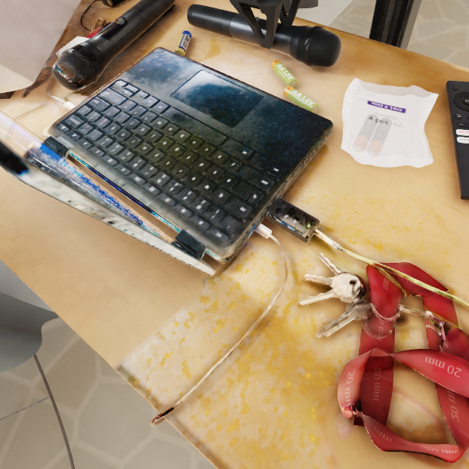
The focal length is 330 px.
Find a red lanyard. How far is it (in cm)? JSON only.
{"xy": [368, 377], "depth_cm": 25.4}
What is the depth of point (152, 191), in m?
0.348
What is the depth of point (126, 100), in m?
0.431
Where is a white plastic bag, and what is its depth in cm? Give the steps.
Pixel: (393, 132)
Opposite edges: (342, 120), (424, 126)
Size in the image = √((424 − 342)² + (126 − 120)²) = 82 px
True size ≈ 9.0 cm
Distance = focal length × true size ÷ size in the image = 330 × 9.0 ÷ 82 = 36.2 cm
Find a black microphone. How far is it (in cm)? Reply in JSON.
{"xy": [290, 41], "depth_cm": 44.1}
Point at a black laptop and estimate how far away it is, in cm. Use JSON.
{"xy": [202, 149], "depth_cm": 37.5}
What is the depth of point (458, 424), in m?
0.233
